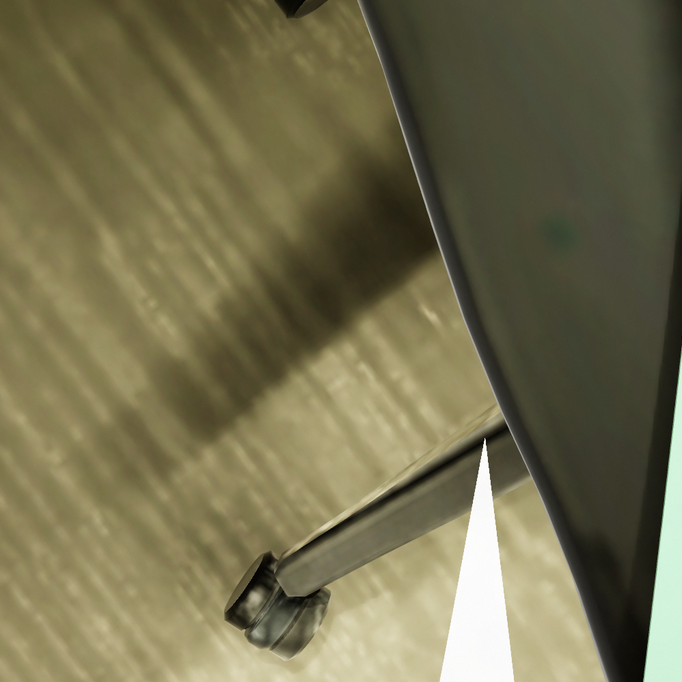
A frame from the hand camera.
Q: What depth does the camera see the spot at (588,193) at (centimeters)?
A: 19.6 centimeters
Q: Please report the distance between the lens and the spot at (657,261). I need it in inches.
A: 7.7 inches
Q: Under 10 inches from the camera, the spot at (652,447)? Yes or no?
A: yes
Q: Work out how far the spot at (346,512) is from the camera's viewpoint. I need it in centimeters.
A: 61.5 centimeters
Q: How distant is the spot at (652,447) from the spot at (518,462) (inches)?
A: 15.2 inches
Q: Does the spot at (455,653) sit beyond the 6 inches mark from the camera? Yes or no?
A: no
